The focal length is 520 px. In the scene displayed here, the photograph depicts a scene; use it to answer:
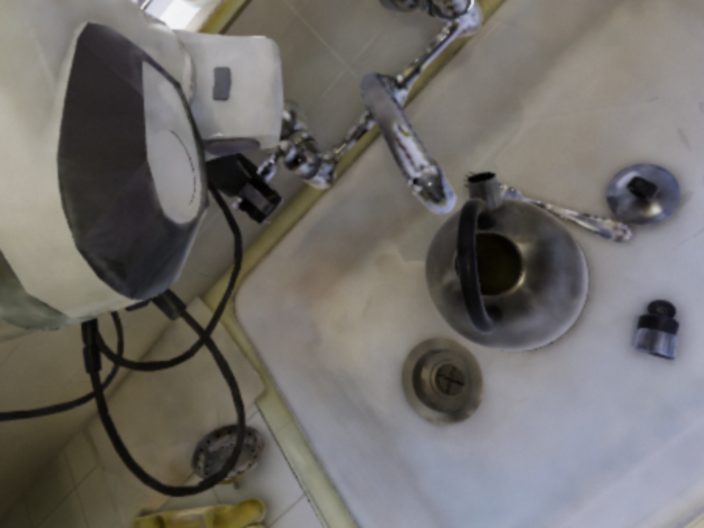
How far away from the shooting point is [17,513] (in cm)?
81.9

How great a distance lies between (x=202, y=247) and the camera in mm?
646

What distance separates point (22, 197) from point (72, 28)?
7.0 centimetres

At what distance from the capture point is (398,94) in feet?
1.60

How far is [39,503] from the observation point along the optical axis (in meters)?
0.80

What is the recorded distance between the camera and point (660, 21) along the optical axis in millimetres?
684

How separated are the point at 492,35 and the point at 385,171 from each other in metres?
0.22

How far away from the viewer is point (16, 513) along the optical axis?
821 millimetres

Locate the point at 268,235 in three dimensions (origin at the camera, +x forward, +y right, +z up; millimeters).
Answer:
(701, -118, 42)

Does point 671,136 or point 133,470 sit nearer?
point 133,470

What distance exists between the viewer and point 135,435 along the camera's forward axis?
734mm

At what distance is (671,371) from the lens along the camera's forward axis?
2.115 ft

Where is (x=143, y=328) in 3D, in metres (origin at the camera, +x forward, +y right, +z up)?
(0.695, -0.286, -0.085)

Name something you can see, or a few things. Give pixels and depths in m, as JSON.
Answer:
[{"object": "faucet spout", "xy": [405, 153], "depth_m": 0.406}, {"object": "metal kettle", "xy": [501, 288], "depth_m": 0.732}]

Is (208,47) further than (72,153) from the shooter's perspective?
Yes

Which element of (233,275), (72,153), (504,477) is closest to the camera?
(72,153)

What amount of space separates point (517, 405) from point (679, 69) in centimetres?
46.9

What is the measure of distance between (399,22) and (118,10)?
0.42 metres
